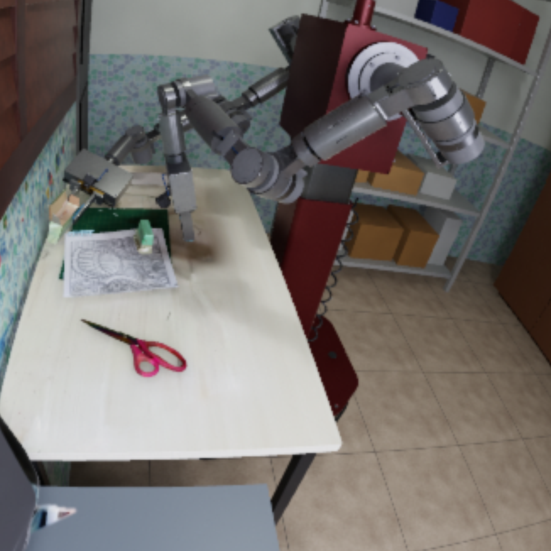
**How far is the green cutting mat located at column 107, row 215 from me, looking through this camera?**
40.3 in

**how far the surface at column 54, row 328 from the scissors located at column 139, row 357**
6.5 in

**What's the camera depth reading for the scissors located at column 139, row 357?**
26.1 in

